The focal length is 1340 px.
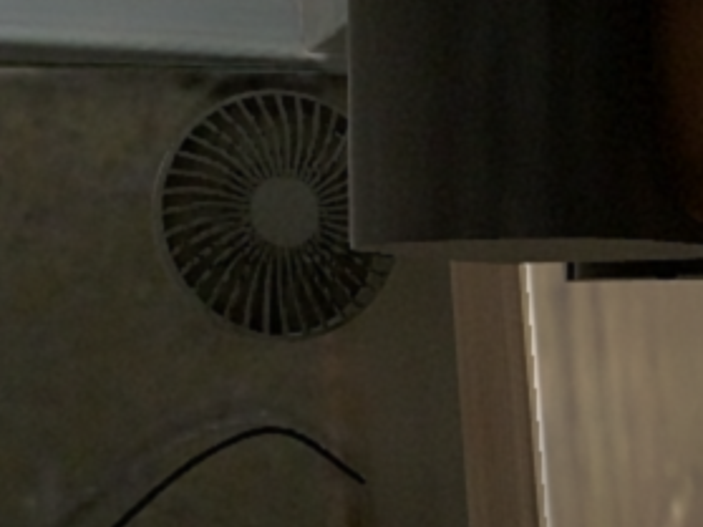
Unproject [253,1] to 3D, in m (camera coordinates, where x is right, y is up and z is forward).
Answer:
(-0.084, 0.224, 1.150)

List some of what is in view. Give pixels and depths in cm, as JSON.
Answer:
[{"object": "floor fan", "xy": [238, 165], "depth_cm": 106.9}]

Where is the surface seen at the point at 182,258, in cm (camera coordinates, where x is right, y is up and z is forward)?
(-13.5, 0.4, 106.7)

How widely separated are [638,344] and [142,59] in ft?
2.98

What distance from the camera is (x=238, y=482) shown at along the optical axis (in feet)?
3.67

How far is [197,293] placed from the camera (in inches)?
42.06

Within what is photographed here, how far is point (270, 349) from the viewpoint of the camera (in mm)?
1148

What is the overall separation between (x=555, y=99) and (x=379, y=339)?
1.15m

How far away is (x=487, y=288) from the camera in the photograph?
0.24 m

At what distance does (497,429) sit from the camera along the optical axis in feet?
0.77

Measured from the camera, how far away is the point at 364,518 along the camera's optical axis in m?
1.16

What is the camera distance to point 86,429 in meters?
1.07

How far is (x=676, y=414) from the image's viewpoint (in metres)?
0.24

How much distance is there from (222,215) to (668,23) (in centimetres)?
101.8
